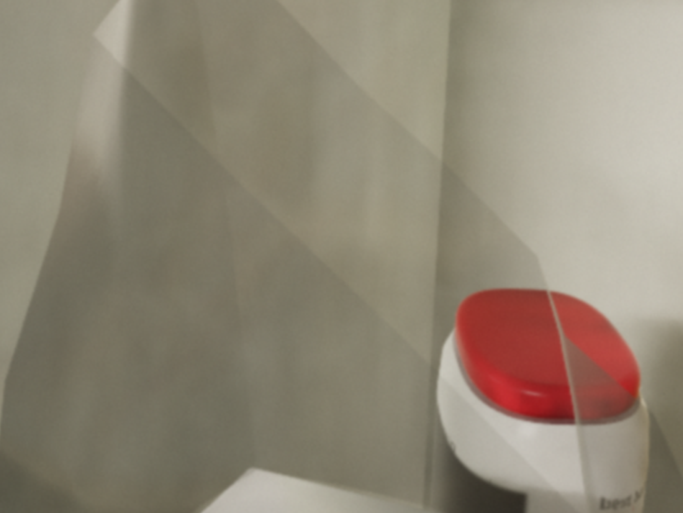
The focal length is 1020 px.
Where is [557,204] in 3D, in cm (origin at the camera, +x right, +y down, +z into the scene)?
(6.0, -1.4, 28.1)

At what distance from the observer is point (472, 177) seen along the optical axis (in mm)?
289

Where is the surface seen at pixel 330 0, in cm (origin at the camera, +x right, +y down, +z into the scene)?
(-0.2, -5.2, 20.8)

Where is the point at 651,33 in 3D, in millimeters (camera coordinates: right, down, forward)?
(79, -57, 260)

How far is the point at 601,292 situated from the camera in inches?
11.13

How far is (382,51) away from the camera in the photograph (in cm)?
23.8

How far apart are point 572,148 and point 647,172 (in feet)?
0.069

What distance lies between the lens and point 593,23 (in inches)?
10.43

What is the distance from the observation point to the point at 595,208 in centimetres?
27.7

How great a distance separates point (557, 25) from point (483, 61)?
0.073 feet

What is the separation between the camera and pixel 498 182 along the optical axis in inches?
11.29

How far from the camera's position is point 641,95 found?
265 millimetres

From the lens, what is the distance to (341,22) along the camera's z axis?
0.215m

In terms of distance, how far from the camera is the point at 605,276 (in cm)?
28.1

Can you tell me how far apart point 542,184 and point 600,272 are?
0.029 m

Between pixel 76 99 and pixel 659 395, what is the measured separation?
20.0 cm
